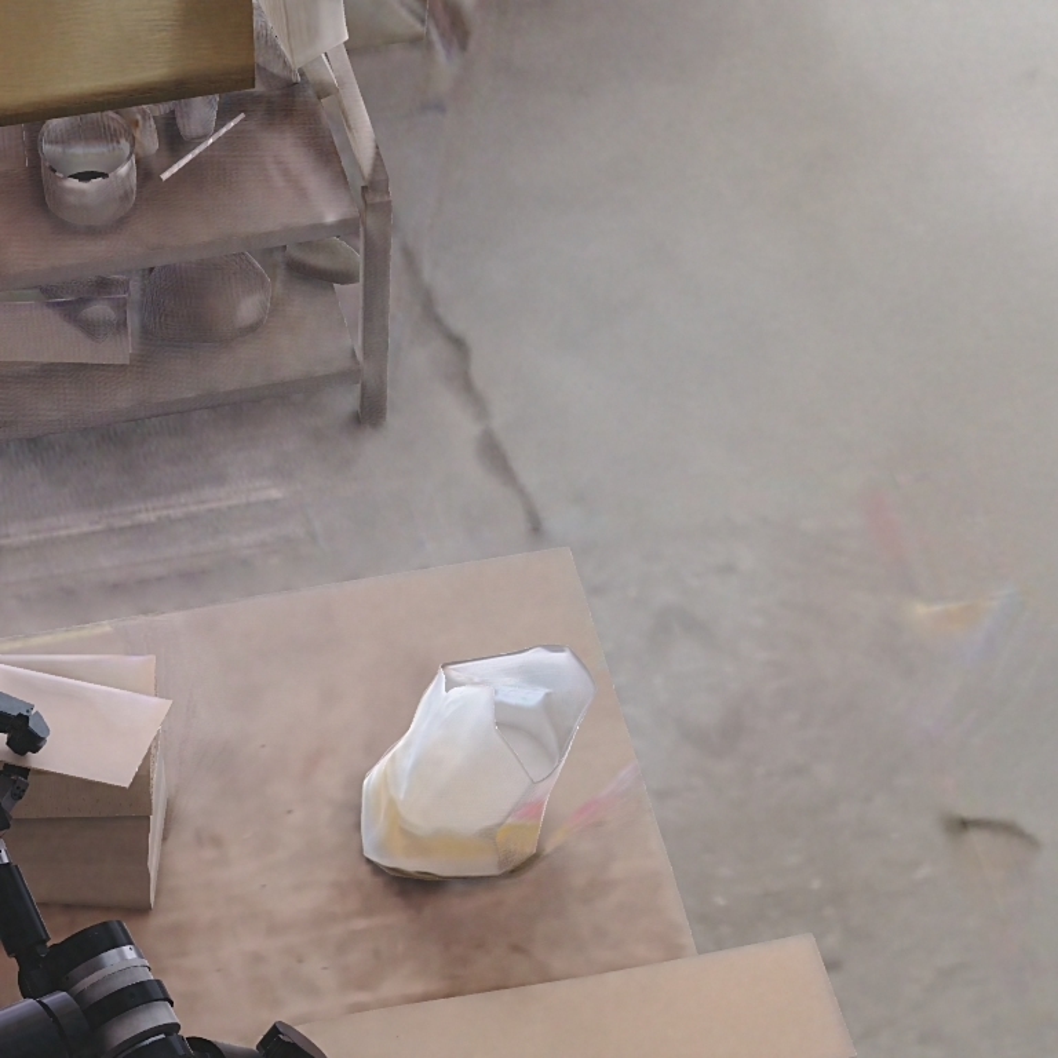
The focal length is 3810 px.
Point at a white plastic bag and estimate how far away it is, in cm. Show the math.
Location: (477, 755)
Endpoints: (424, 880), (512, 651)
Span in pixels = √((512 − 424)² + (880 − 651)²) = 245 px
Actual span ≈ 29.1 cm
Depth = focal length × actual span / span in pixels = 3810 × 29.1 / 245 = 452.5 cm
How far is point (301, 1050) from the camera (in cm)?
397.7
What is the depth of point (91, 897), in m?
4.513
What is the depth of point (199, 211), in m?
5.758
